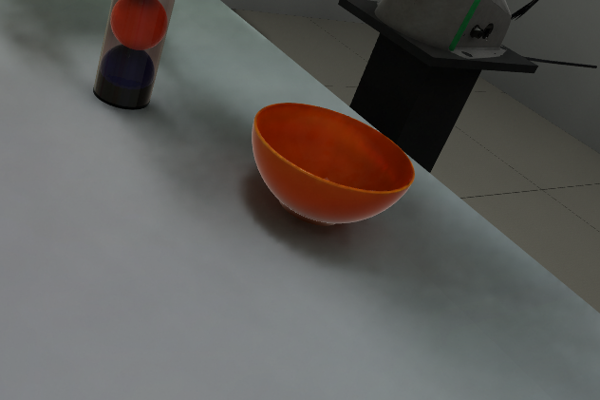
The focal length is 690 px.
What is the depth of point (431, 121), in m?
1.006
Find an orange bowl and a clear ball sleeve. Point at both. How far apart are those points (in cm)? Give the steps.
Orange bowl: at (346, 154), depth ≈ 52.1 cm
Clear ball sleeve: at (136, 31), depth ≈ 50.4 cm
Offset in the image plane ≈ 17.9 cm
Depth offset = 52.1 - 50.4 = 1.7 cm
Straight-line distance = √(offset in the image plane² + depth offset²) = √(17.9² + 1.7²) = 18.0 cm
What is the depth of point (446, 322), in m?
0.426
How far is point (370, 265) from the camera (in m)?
0.455
